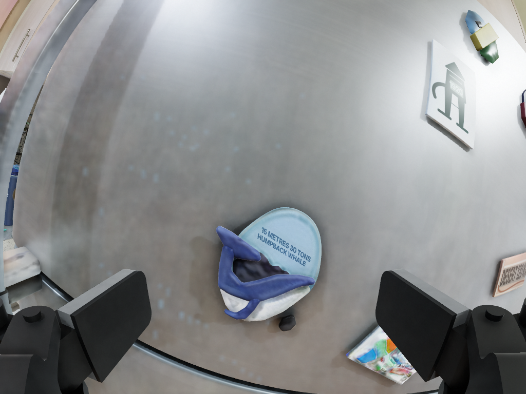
| forward gap from the fingertips along the gripper's axis to the white flat rectangular block @ column 445, row 111 | 5.2 centimeters |
| the rectangular magnet @ column 505, row 275 relative offset (hand frame) | 25.1 centimeters right, 4.8 centimeters down and 5.0 centimeters forward |
| measured depth of the surface at column 408, row 58 | 12.7 centimeters |
| the surface at column 251, row 252 vs the surface at column 161, row 225 gripper proximity | The surface at column 251, row 252 |
